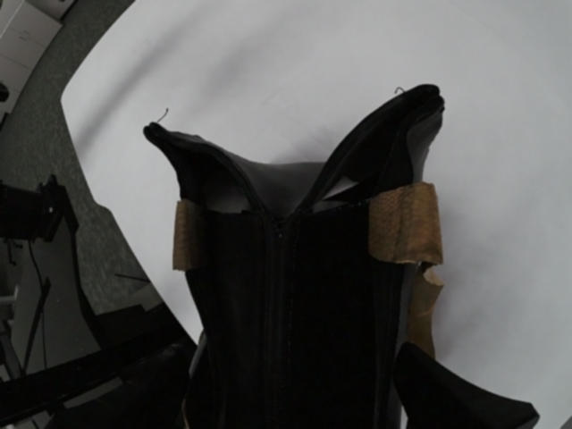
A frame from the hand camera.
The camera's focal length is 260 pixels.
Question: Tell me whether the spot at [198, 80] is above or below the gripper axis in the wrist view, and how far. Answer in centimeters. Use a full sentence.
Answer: The up/down offset of the spot at [198, 80] from the tool axis, in the gripper's frame, is 20.4 centimeters up.

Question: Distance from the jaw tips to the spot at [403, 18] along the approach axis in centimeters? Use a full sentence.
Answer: Looking down the gripper's axis, the fingertips are behind the spot at [403, 18] by 21.0 centimeters.

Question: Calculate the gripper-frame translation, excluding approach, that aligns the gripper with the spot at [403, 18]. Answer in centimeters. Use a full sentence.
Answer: To point right at the spot at [403, 18], I need to shift 15.2 centimeters right and 28.9 centimeters up.

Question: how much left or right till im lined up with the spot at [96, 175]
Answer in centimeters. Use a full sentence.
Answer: Seen from the wrist camera, the spot at [96, 175] is offset from the fingertips by 31.8 centimeters left.

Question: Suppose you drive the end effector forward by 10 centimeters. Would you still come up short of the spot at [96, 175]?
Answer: Yes.

